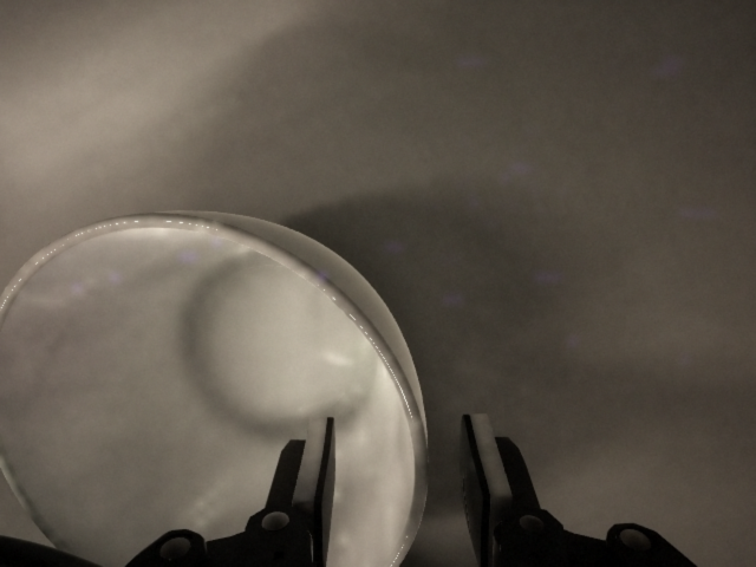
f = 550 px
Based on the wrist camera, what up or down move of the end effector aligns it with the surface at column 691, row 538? Jog 2.7 inches down.
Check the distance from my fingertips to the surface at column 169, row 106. Looks like 5.6 inches.
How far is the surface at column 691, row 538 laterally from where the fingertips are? About 4.6 inches right, I think.
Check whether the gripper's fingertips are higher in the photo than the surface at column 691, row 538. Yes.
